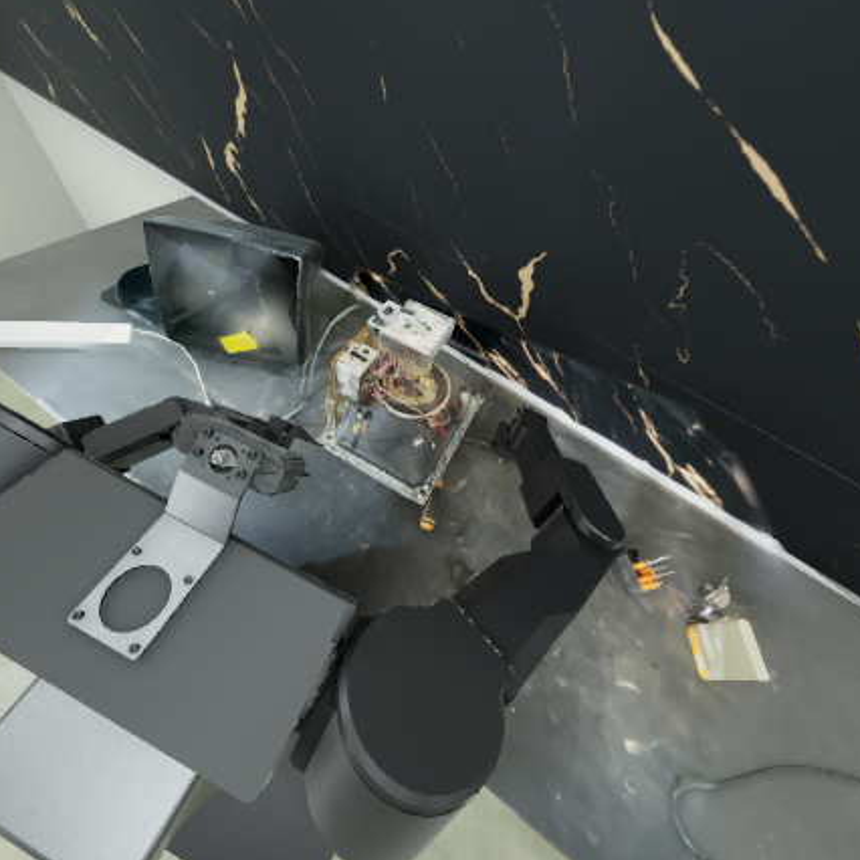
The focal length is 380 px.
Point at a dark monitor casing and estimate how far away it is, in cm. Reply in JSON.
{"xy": [235, 311], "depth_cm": 107.7}
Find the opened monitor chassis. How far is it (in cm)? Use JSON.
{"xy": [386, 461], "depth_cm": 82.5}
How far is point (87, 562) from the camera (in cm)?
25.6
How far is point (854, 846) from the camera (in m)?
0.661
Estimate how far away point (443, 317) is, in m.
0.718
